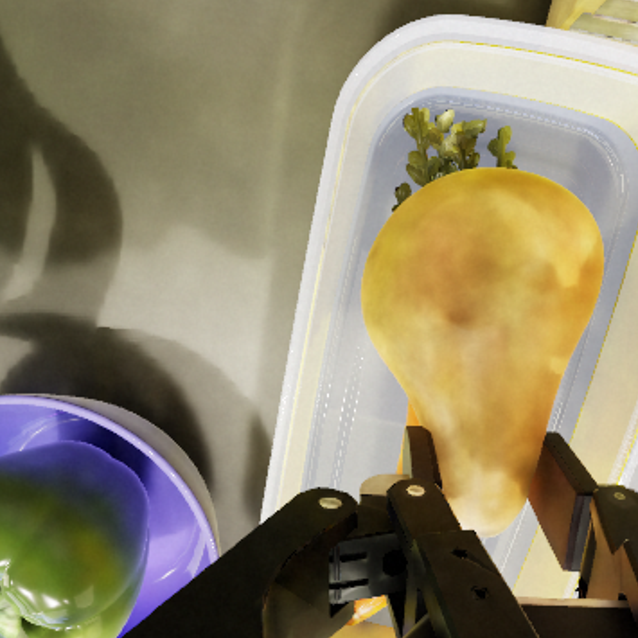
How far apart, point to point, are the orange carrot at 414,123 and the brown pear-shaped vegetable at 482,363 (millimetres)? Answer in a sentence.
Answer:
The distance separating the orange carrot at 414,123 and the brown pear-shaped vegetable at 482,363 is roughly 88 millimeters.
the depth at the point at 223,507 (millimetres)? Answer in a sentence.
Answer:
From the viewpoint of this photo, the point at 223,507 is 267 millimeters away.
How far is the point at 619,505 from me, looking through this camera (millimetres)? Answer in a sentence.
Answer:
Looking through the camera, the point at 619,505 is about 112 millimeters away.
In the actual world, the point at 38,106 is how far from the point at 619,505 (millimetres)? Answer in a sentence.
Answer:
The direct distance between the point at 38,106 and the point at 619,505 works out to 247 millimeters.
